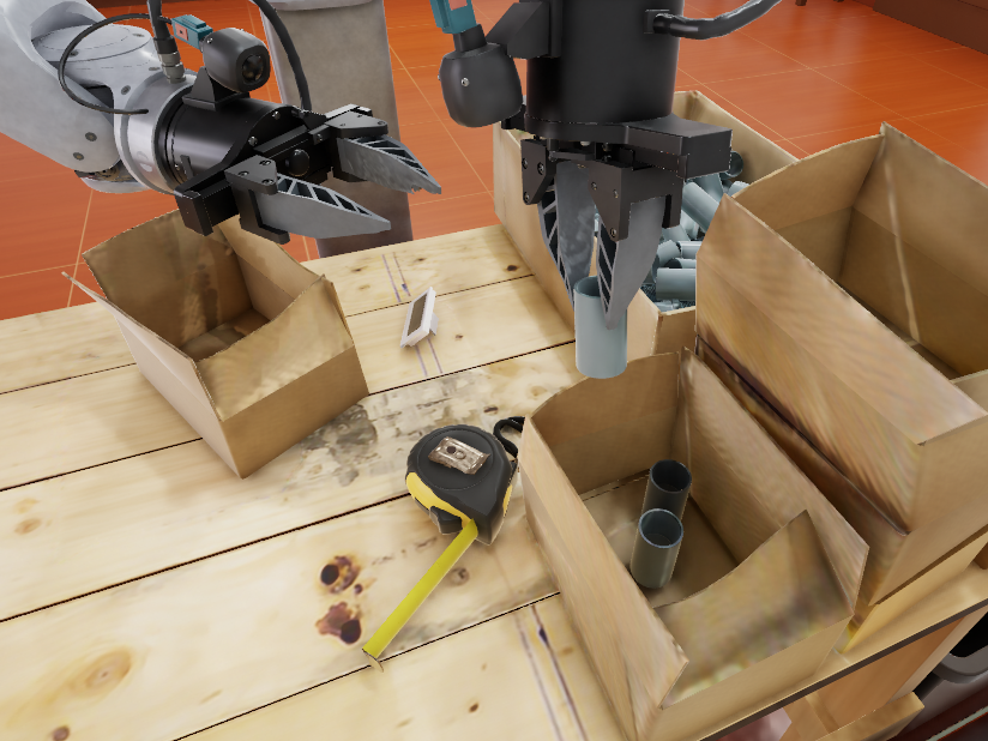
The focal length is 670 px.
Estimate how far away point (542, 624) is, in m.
0.419
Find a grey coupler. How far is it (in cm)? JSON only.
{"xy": [591, 341], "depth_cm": 34.8}
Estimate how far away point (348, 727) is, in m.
0.373
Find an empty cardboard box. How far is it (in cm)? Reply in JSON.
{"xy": [950, 392], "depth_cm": 27.0}
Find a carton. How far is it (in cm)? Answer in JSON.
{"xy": [905, 592], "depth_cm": 38.9}
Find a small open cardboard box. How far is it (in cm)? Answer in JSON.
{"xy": [246, 396], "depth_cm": 46.0}
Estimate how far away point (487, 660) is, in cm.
40.2
